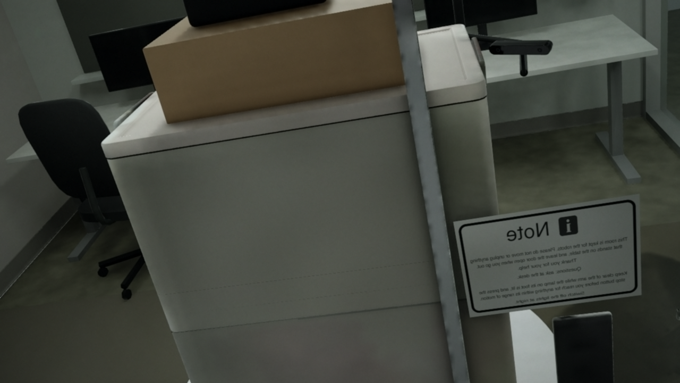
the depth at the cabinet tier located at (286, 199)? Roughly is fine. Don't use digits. thirty-two inches
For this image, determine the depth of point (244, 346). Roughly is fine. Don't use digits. thirty-seven inches
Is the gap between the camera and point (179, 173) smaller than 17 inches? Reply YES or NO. NO
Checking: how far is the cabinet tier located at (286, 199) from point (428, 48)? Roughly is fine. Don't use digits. twelve inches
